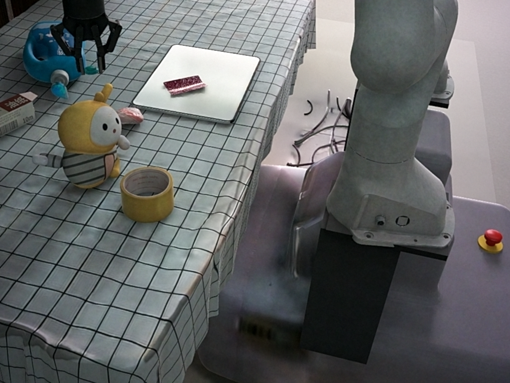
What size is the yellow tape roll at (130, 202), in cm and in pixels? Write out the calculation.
Actual span ≈ 8.7 cm
Edge pixels: (121, 196), (173, 193)
Span in the image = √((173 - 121)² + (196 - 193)²) = 52 px
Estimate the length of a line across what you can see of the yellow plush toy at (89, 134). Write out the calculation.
Actual span ≈ 11.5 cm
Edge pixels: (60, 115), (116, 153)
Span in the image = √((116 - 60)² + (153 - 115)²) = 68 px
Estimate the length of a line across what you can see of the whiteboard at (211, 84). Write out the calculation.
Actual span ≈ 22.8 cm
Edge pixels: (150, 74), (247, 91)
Span in the image = √((247 - 150)² + (91 - 74)²) = 98 px
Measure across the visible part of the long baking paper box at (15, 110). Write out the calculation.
Actual span ≈ 5.9 cm
Edge pixels: (9, 98), (23, 125)
Span in the image = √((23 - 9)² + (125 - 98)²) = 30 px
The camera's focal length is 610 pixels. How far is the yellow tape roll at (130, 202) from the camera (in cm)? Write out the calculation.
Depth = focal length × actual span / span in the image = 610 × 8.7 / 52 = 102.1 cm
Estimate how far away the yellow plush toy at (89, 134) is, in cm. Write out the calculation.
Depth = focal length × actual span / span in the image = 610 × 11.5 / 68 = 103.2 cm
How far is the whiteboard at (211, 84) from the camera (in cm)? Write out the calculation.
Depth = focal length × actual span / span in the image = 610 × 22.8 / 98 = 141.9 cm
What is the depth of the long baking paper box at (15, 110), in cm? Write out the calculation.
Depth = focal length × actual span / span in the image = 610 × 5.9 / 30 = 120.0 cm
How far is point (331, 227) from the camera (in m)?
1.038
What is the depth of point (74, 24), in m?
1.141
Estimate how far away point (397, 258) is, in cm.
105.3
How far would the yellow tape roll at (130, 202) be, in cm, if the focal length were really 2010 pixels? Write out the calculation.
Depth = focal length × actual span / span in the image = 2010 × 8.7 / 52 = 336.3 cm
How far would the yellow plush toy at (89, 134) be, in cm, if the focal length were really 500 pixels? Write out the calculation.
Depth = focal length × actual span / span in the image = 500 × 11.5 / 68 = 84.6 cm
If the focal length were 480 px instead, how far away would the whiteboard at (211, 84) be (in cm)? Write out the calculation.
Depth = focal length × actual span / span in the image = 480 × 22.8 / 98 = 111.7 cm
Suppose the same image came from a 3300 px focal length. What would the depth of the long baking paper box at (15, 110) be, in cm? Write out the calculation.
Depth = focal length × actual span / span in the image = 3300 × 5.9 / 30 = 649.0 cm
